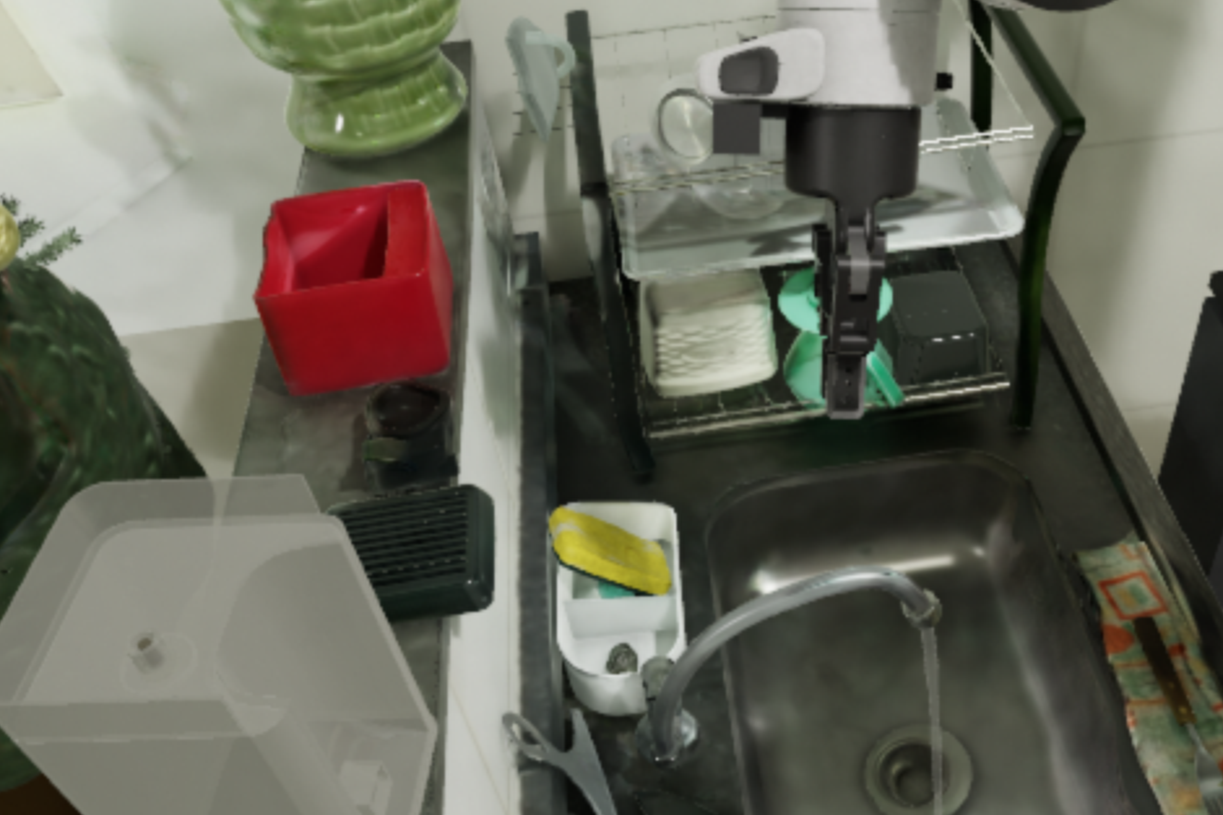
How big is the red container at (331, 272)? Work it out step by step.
Actual span ~ 14.4 cm
Edges: (336, 190), (369, 385)
Span in the image = sqrt((369 - 336)**2 + (385 - 190)**2) = 198 px
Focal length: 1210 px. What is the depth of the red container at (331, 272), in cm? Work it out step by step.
Depth = focal length * actual span / span in the image = 1210 * 14.4 / 198 = 88.0 cm
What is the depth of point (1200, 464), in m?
1.207
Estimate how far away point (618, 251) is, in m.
1.325
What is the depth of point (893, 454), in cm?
120.1
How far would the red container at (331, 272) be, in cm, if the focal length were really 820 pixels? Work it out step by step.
Depth = focal length * actual span / span in the image = 820 * 14.4 / 198 = 59.6 cm
